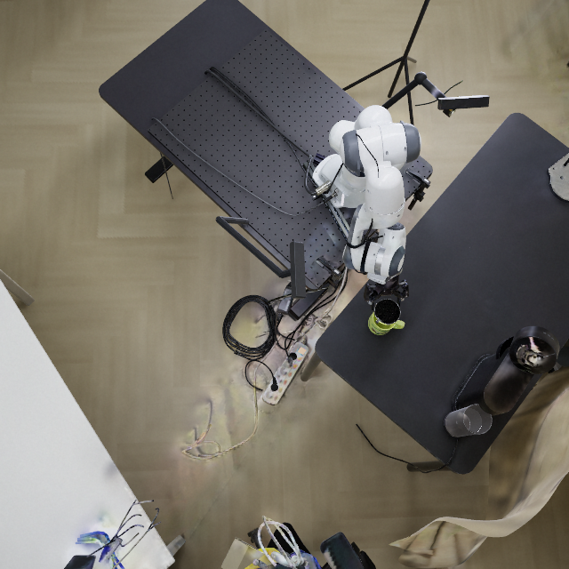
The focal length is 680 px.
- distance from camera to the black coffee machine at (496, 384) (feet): 6.9
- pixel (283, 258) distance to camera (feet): 8.1
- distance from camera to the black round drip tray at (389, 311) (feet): 7.5
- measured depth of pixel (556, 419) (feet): 7.5
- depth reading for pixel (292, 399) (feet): 10.1
